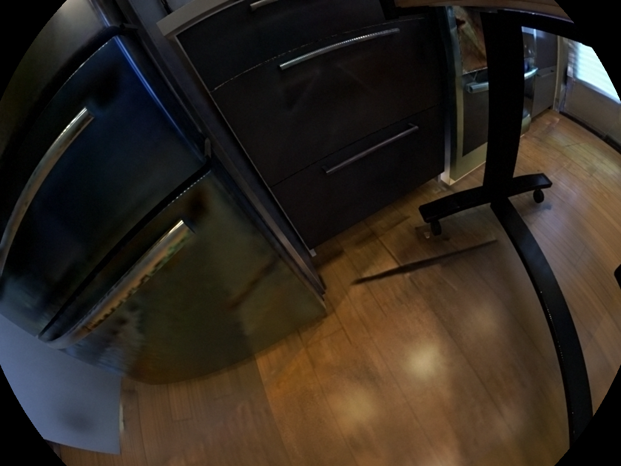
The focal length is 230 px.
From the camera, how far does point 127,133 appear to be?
215 millimetres

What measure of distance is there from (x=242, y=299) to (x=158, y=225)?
0.848 feet

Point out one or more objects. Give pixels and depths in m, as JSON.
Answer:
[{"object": "counter drawer", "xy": [384, 174], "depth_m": 0.747}]

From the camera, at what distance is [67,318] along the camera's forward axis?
0.991 ft

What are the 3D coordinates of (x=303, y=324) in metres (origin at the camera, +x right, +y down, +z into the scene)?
(-0.022, 0.286, 0.690)

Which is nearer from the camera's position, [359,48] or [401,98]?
[359,48]

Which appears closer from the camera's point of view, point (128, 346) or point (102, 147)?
point (102, 147)

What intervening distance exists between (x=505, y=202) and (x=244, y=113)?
873 mm

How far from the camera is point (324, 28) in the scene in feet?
1.287

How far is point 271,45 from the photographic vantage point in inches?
15.30

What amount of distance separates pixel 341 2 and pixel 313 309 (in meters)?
0.829

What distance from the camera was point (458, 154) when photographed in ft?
2.400

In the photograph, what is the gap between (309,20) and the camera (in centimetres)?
37.0

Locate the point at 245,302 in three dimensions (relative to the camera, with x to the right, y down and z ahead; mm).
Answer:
(-150, 159, 503)

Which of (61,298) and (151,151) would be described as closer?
(151,151)

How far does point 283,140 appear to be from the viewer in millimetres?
554

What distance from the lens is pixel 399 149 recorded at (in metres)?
0.699

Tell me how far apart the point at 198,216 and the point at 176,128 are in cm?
14.2
